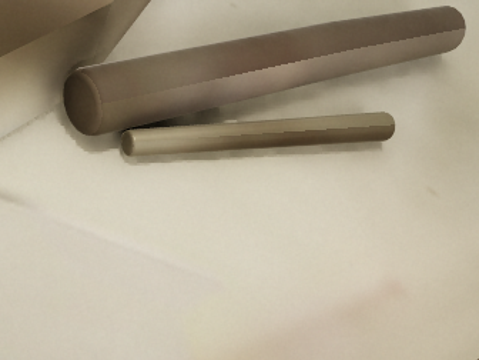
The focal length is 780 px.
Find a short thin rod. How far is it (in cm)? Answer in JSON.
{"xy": [258, 129], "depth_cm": 24.2}
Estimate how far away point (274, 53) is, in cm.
25.5
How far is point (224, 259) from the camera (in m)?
0.213
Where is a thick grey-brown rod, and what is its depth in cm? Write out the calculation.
Position in the image: (221, 65)
Endpoints: (259, 34), (270, 94)
Span in pixels = √((270 - 259)² + (94 - 34)²) = 61 px
Actual span ≈ 2.0 cm
Depth = focal length · actual span / span in pixels = 780 · 2.0 / 61 = 25.6 cm
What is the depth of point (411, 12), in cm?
31.6
